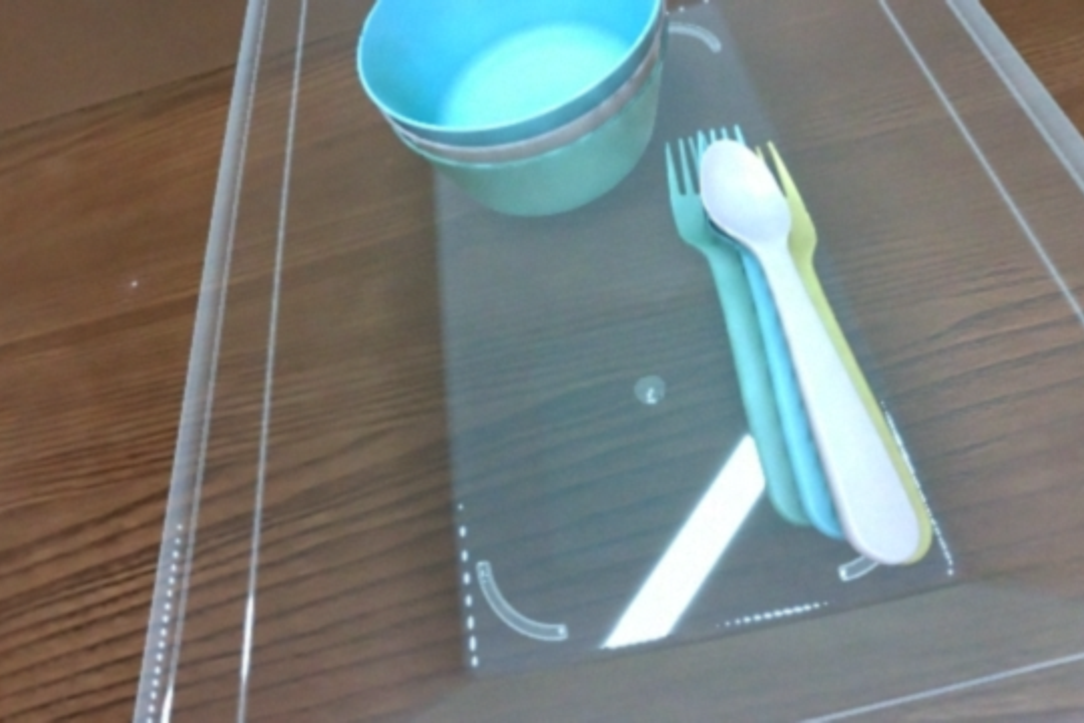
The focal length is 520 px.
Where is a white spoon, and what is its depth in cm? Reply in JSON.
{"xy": [828, 408], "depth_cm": 15.4}
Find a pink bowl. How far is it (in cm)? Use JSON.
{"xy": [508, 155], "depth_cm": 18.4}
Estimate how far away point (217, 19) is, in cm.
30.7
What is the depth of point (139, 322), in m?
0.26
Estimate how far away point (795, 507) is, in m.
0.16
